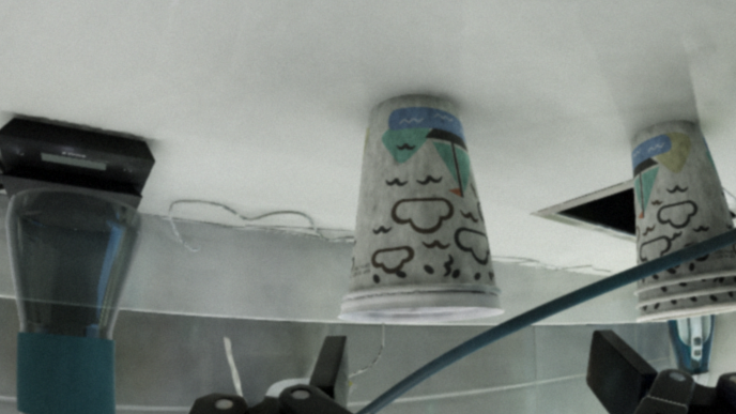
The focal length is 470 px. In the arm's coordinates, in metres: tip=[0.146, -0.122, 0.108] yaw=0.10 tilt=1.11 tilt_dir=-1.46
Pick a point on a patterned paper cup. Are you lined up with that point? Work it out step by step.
Patterned paper cup: at (420, 235)
Going straight down, the gripper lands at: (444, 27)
Error right in the image ≈ -0.013 m
Error up in the image ≈ -0.050 m
Image right, in the arm's axes = (cos(yaw), sin(yaw)) = (cos(0.10), sin(0.10)) = (0.995, 0.100)
Image up, in the arm's axes = (-sin(yaw), cos(yaw)) = (-0.100, 0.995)
Move = error right × image right + error up × image up = -0.013 × (0.995, 0.100) + (-0.050) × (-0.100, 0.995) = (-0.008, -0.051) m
New position = tip + move = (0.146, -0.122) + (-0.008, -0.051) = (0.138, -0.173) m
Length of the move = √((-0.008)² + (-0.051)²) = 0.052 m
Lined up (within 0.02 m)? 0.052 ≥ 0.02, so no
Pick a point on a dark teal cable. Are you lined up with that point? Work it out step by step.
Dark teal cable: at (562, 303)
Going straight down, the gripper lands at: (444, 27)
Error right in the image ≈ 0.071 m
Error up in the image ≈ -0.092 m
Image right, in the arm's axes = (cos(yaw), sin(yaw)) = (cos(0.10), sin(0.10)) = (0.995, 0.100)
Image up, in the arm's axes = (-sin(yaw), cos(yaw)) = (-0.100, 0.995)
Move = error right × image right + error up × image up = 0.071 × (0.995, 0.100) + (-0.092) × (-0.100, 0.995) = (0.080, -0.084) m
New position = tip + move = (0.146, -0.122) + (0.080, -0.084) = (0.226, -0.206) m
Length of the move = √(0.080² + (-0.084)²) = 0.116 m
Lined up (within 0.02 m)? 0.116 ≥ 0.02, so no
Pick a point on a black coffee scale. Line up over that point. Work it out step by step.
Black coffee scale: at (76, 164)
Going straight down, the gripper lands at: (444, 27)
Error right in the image ≈ -0.252 m
Error up in the image ≈ -0.082 m
Image right, in the arm's axes = (cos(yaw), sin(yaw)) = (cos(0.10), sin(0.10)) = (0.995, 0.100)
Image up, in the arm's axes = (-sin(yaw), cos(yaw)) = (-0.100, 0.995)
Move = error right × image right + error up × image up = -0.252 × (0.995, 0.100) + (-0.082) × (-0.100, 0.995) = (-0.243, -0.107) m
New position = tip + move = (0.146, -0.122) + (-0.243, -0.107) = (-0.097, -0.229) m
Length of the move = √((-0.243)² + (-0.107)²) = 0.266 m
Already lined up (within 0.02 m)? 0.266 ≥ 0.02, so no
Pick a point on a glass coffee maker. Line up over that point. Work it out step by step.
Glass coffee maker: at (73, 399)
Going straight down, the gripper lands at: (444, 27)
Error right in the image ≈ -0.270 m
Error up in the image ≈ -0.126 m
Image right, in the arm's axes = (cos(yaw), sin(yaw)) = (cos(0.10), sin(0.10)) = (0.995, 0.100)
Image up, in the arm's axes = (-sin(yaw), cos(yaw)) = (-0.100, 0.995)
Move = error right × image right + error up × image up = -0.270 × (0.995, 0.100) + (-0.126) × (-0.100, 0.995) = (-0.256, -0.152) m
New position = tip + move = (0.146, -0.122) + (-0.256, -0.152) = (-0.110, -0.274) m
Length of the move = √((-0.256)² + (-0.152)²) = 0.298 m
Already lined up (within 0.02 m)? 0.298 ≥ 0.02, so no
